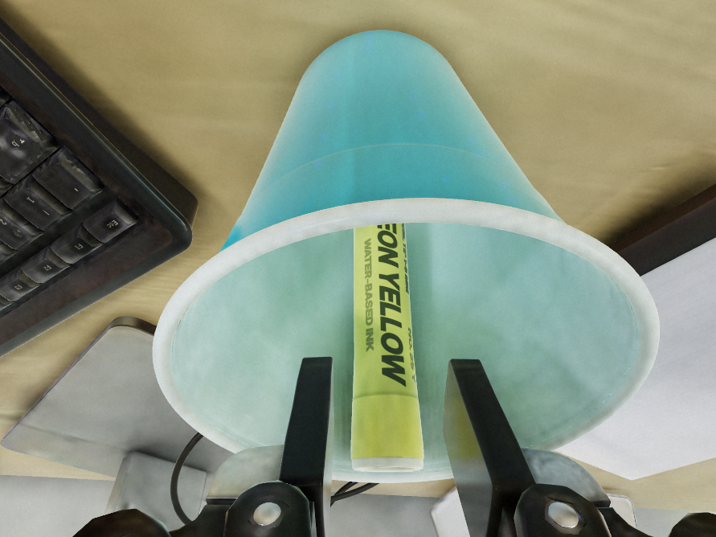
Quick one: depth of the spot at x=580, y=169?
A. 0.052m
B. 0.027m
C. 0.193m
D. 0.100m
C. 0.193m
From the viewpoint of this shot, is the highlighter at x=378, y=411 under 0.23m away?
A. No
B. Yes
B. Yes
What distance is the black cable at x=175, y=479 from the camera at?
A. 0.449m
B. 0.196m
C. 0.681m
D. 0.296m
D. 0.296m
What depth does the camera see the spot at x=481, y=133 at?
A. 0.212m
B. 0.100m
B. 0.100m
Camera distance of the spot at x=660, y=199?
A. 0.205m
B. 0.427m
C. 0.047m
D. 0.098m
A. 0.205m
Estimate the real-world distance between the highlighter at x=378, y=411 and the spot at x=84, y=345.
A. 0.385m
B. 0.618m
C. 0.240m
C. 0.240m
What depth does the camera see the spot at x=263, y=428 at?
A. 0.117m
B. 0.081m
A. 0.117m
